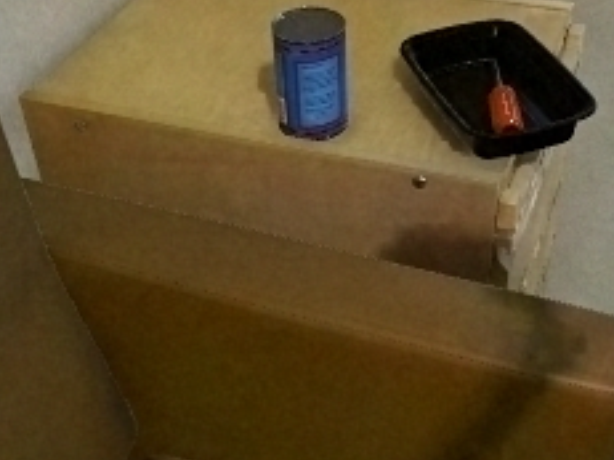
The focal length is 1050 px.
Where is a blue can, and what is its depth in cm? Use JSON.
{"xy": [312, 78], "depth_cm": 105.3}
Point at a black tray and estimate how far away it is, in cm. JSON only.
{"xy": [556, 94], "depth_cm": 110.9}
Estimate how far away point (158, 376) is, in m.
1.125
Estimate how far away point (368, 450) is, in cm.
107.0
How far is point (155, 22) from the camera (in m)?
1.304
